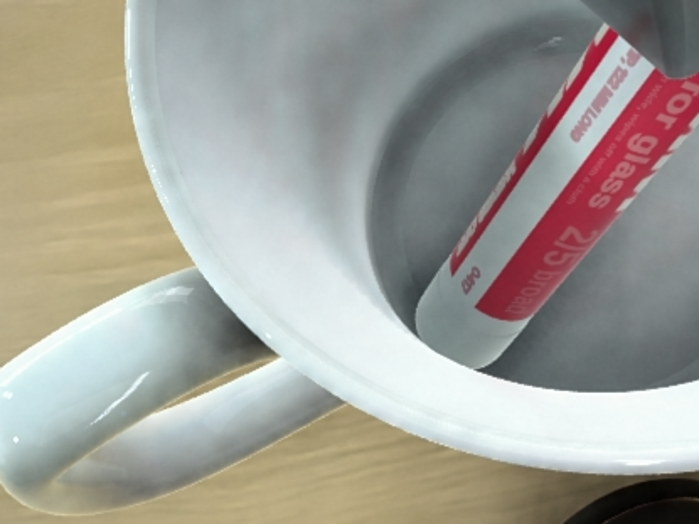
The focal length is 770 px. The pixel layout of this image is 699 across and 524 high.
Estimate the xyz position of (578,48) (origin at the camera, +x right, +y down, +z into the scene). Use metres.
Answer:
(0.047, -0.044, 0.156)

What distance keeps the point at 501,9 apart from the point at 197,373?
101 millimetres

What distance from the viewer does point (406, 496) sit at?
152mm

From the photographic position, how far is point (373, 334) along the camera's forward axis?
0.248ft

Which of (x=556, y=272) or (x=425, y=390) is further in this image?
(x=556, y=272)

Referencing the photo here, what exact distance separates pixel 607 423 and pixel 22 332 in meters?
0.15

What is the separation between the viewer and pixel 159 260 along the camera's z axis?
0.18 meters

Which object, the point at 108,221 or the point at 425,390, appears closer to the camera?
the point at 425,390

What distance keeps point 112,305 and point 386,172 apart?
0.284 feet

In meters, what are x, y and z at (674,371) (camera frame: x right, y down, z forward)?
(0.061, 0.020, 0.137)

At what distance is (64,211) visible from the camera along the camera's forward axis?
187mm

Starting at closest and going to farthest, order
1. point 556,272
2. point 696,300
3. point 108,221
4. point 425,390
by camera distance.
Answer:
point 425,390
point 556,272
point 696,300
point 108,221

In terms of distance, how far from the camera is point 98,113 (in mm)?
190

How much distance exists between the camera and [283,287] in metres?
0.07

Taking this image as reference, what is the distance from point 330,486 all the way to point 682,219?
88 mm

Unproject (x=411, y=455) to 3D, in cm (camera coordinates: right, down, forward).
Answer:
(1.3, 3.9, 15.3)

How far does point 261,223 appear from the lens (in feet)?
0.26

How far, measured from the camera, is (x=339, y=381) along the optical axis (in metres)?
0.06

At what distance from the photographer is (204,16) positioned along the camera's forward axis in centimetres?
8.5

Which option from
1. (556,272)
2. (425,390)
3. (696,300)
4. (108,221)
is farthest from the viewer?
(108,221)

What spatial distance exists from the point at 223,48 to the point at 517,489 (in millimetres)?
101

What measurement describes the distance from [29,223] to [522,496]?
127 millimetres

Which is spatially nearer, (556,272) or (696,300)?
(556,272)
